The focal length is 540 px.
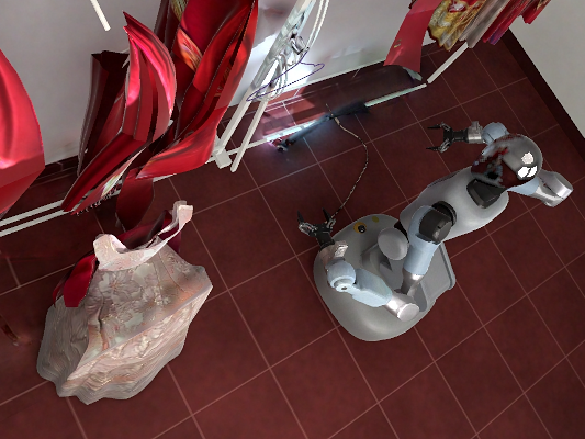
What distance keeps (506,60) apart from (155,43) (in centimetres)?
337.5

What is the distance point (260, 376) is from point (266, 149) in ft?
3.810

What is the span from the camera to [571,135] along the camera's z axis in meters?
3.817

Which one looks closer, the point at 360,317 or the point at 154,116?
the point at 154,116

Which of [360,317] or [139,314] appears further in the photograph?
[360,317]

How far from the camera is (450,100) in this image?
3.533 m

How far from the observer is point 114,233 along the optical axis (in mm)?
2406

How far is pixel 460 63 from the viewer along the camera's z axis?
12.142 ft

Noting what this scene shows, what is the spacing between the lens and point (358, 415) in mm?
2534

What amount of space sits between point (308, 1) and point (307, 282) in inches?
54.45

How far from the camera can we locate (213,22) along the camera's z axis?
4.375ft

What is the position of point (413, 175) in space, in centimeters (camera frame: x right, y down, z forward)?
(70.3, -25.9, 318.7)

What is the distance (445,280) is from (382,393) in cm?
65.7

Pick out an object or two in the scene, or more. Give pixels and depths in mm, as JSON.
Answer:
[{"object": "dark red cloth", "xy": [80, 276], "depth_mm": 1680}, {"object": "pink floral gown", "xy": [143, 338], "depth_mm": 1734}, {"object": "white clothes rack", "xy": [218, 152], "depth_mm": 2676}]

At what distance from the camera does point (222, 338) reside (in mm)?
2421

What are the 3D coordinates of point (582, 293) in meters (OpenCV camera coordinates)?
(1.761, 0.451, 3.354)

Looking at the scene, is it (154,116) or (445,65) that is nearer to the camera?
(154,116)

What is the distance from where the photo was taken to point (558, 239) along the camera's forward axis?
3.443 metres
